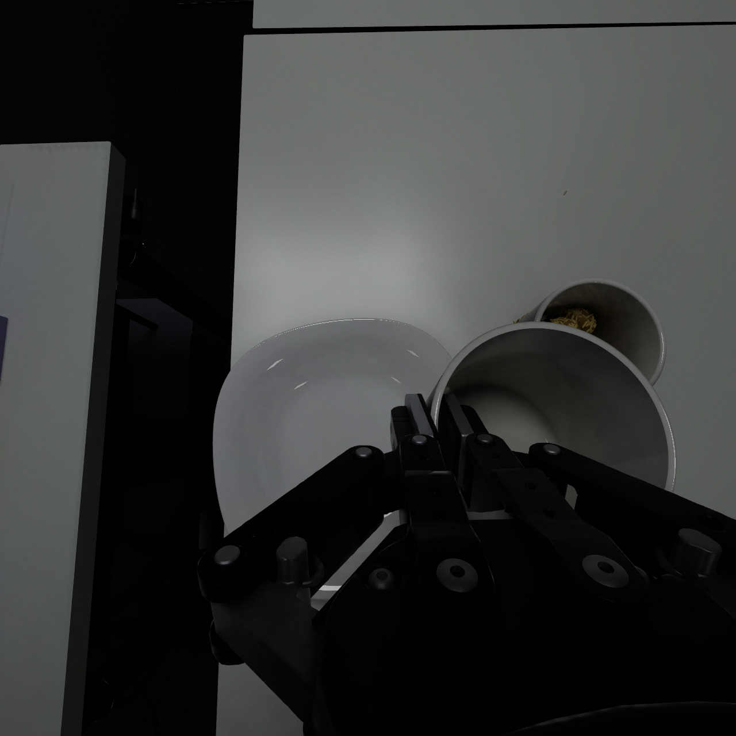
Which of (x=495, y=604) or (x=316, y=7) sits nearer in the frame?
(x=495, y=604)

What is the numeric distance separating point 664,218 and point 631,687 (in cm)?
44.7

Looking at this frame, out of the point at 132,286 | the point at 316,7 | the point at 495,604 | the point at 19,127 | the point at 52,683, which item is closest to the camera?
the point at 495,604

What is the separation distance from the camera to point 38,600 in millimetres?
310

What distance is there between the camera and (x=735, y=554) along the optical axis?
82 mm

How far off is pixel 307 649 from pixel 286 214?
37.7 cm

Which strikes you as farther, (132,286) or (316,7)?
(132,286)

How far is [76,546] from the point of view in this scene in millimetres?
317

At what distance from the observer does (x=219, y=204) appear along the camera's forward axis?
3.887ft

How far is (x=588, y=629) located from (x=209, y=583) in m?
0.068

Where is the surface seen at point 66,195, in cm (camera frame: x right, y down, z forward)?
(-28.0, -16.0, 36.6)

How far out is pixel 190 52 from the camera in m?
1.272

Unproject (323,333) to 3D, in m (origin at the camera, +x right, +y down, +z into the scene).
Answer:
(-0.037, -0.029, 0.324)

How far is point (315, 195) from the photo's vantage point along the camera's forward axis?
1.262ft

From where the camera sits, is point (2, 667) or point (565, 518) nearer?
point (565, 518)

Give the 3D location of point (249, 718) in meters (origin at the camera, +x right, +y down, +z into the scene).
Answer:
(-0.094, 0.278, 0.312)

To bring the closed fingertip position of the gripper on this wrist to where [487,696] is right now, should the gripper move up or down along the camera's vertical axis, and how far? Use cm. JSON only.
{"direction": "down", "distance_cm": 2.7}

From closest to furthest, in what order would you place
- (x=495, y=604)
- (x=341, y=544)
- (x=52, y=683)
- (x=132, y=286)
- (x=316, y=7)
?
(x=495, y=604)
(x=341, y=544)
(x=52, y=683)
(x=316, y=7)
(x=132, y=286)

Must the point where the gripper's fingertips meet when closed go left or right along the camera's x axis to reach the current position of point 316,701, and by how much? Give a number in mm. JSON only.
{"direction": "left", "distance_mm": 33}

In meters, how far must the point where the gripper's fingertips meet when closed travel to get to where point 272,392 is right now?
0.197

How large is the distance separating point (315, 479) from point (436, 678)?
56mm

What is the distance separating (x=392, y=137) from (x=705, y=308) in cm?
33.8

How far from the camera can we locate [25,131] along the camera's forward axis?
4.033 feet

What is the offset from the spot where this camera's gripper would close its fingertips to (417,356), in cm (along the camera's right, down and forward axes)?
(1.5, -2.9, 15.9)

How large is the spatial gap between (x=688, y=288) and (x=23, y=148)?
64.1 cm

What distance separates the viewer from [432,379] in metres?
0.327

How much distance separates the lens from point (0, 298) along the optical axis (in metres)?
0.350
